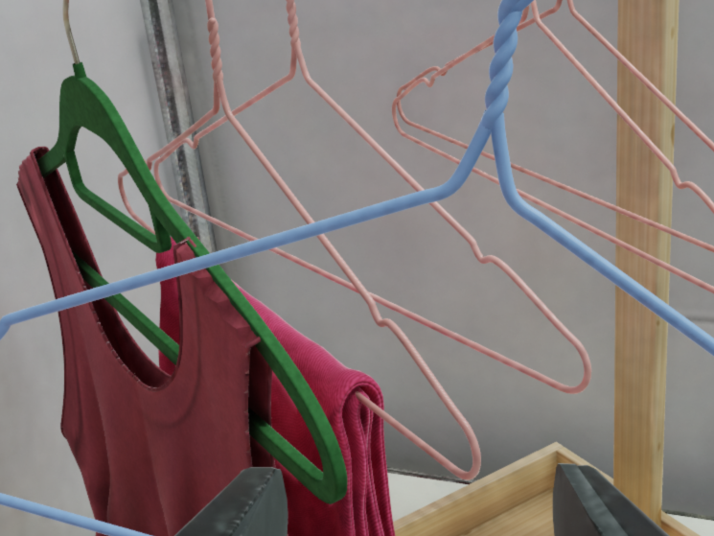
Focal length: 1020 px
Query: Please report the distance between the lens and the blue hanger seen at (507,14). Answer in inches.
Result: 8.9 in.
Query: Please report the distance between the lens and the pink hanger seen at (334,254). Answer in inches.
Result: 17.9 in.
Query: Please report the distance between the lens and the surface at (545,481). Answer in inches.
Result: 36.8 in.
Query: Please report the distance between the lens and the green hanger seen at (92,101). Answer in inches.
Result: 18.7 in.
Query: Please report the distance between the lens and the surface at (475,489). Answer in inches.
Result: 35.0 in.
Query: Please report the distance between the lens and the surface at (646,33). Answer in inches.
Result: 26.3 in.
